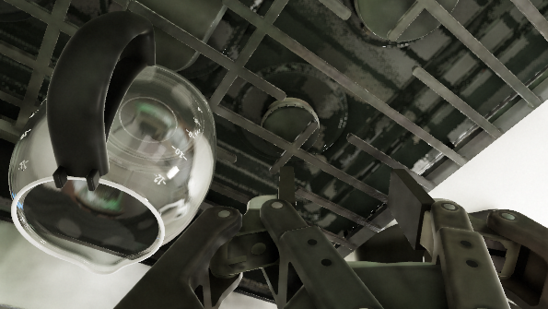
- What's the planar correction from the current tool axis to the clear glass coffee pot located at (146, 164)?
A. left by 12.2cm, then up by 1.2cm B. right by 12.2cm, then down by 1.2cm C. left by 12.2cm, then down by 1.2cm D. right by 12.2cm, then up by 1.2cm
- C. left by 12.2cm, then down by 1.2cm
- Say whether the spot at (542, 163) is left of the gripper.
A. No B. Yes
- A. No
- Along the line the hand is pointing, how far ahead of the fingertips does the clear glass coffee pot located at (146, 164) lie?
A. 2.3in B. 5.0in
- A. 2.3in
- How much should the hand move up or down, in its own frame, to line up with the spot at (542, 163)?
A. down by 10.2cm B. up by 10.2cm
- A. down by 10.2cm
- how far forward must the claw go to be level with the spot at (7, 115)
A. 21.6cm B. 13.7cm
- A. 21.6cm
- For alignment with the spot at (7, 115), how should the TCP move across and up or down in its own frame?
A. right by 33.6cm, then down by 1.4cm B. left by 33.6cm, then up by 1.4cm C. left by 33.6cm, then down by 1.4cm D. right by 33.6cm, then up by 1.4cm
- C. left by 33.6cm, then down by 1.4cm
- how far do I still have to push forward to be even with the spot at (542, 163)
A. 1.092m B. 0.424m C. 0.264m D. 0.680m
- C. 0.264m
